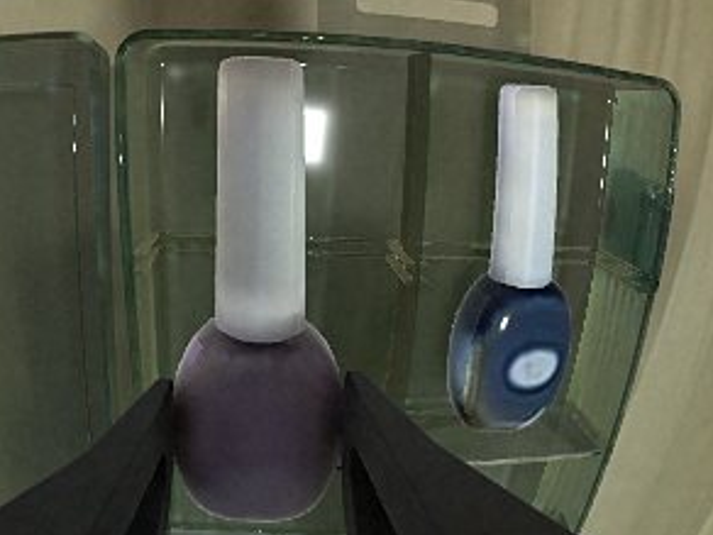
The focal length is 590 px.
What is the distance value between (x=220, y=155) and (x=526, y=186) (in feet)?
0.247

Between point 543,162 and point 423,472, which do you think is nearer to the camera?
point 423,472

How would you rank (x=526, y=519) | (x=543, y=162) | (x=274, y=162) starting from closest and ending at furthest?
1. (x=526, y=519)
2. (x=274, y=162)
3. (x=543, y=162)

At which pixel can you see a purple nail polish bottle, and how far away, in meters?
[240,404], 0.100 meters

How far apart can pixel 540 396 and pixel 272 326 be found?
85 millimetres

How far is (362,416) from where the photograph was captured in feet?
0.306

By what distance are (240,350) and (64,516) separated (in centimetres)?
4.6

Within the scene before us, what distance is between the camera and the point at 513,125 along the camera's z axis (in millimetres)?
133

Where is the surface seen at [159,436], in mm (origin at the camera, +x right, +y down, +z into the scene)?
(-32, 29, 91)

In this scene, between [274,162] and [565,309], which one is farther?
[565,309]

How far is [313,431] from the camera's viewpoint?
0.341 feet

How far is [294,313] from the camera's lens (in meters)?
0.101

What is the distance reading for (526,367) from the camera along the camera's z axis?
0.477 ft

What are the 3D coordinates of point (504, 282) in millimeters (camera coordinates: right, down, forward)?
(37, 4, 144)

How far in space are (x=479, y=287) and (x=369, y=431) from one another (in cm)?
6.9

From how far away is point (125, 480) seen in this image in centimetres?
6.9

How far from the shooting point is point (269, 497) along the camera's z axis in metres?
0.106

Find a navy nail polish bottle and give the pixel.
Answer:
(509,343)

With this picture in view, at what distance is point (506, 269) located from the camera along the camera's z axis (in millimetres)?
143
